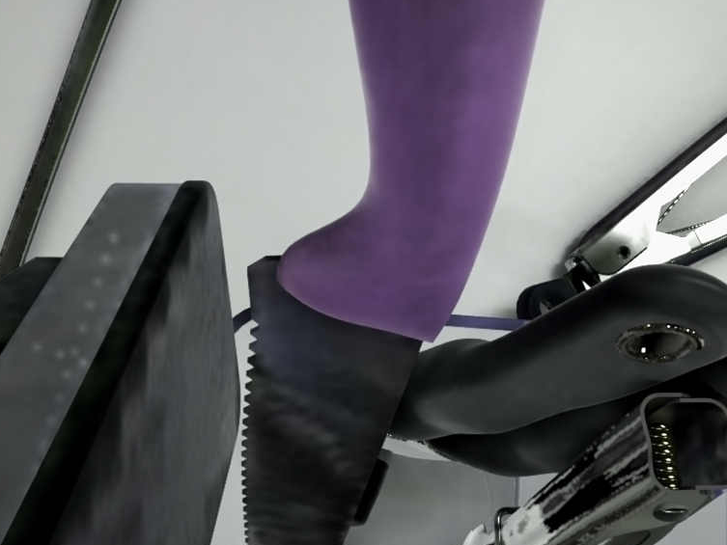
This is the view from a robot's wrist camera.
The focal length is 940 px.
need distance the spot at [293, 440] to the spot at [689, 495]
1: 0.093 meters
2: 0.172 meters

1

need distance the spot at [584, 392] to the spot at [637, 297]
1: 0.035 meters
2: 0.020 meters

1

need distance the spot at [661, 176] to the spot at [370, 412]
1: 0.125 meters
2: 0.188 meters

2

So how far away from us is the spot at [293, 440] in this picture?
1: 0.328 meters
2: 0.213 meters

2

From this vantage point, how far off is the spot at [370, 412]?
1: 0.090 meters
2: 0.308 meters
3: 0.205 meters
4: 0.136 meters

3

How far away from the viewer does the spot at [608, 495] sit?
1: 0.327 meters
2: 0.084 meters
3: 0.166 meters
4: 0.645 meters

3

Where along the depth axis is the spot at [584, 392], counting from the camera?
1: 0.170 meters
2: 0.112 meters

1

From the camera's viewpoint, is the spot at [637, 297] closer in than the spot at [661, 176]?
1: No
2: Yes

2

